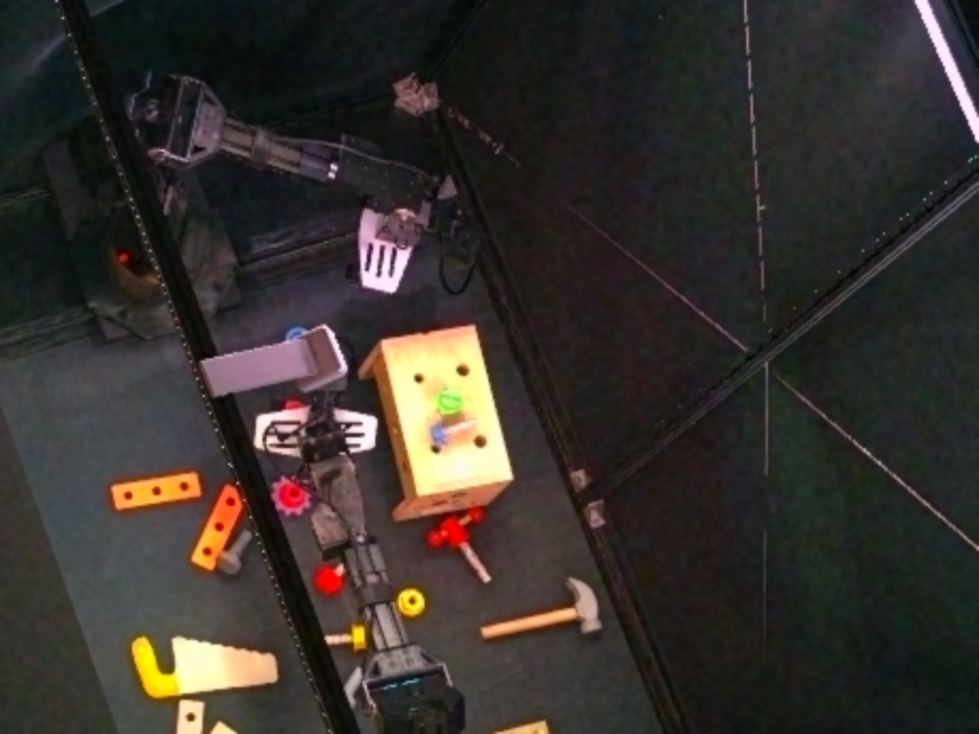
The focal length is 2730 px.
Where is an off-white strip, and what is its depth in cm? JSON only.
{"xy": [186, 732], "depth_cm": 332.3}
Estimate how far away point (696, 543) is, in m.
3.27
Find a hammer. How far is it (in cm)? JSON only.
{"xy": [585, 607], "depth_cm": 347.7}
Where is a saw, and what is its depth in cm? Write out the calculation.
Position in the image: (218, 673)
Edges: (137, 667), (277, 667)
Apparent span = 277 − 137 = 140 px
Actual span ≈ 17.4 cm
Distance = focal length × actual span / apparent span = 2730 × 17.4 / 140 = 339.3 cm
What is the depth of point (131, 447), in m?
3.42
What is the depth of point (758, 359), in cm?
292.1
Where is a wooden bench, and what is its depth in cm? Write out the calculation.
Position in the image: (472, 479)
Edges: (413, 335), (456, 509)
Apparent span = √((456 − 413)² + (509 − 335)²) = 179 px
Actual span ≈ 23.9 cm
Distance = focal length × actual span / apparent span = 2730 × 23.9 / 179 = 364.5 cm
